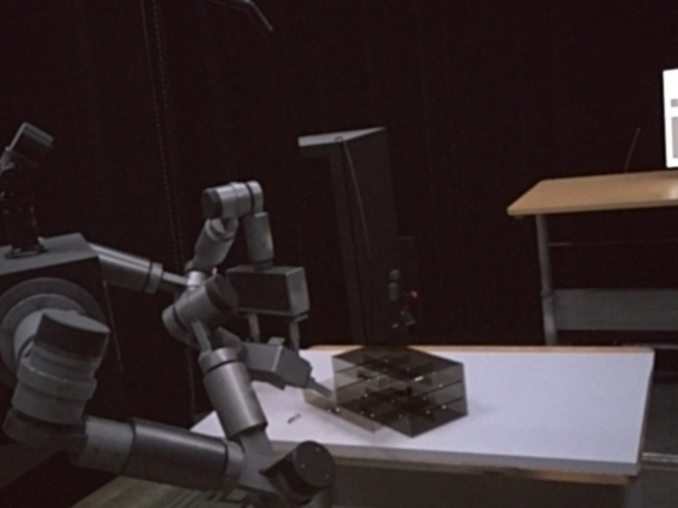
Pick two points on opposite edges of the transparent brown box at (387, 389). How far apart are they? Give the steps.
Actual size ≈ 27.9 cm
Opposite edges: (333, 373), (468, 413)
Apparent size = √((468 - 333)² + (413 - 373)²) = 141 px
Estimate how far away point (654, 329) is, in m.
2.924
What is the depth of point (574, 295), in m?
3.022
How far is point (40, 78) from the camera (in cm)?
222.6
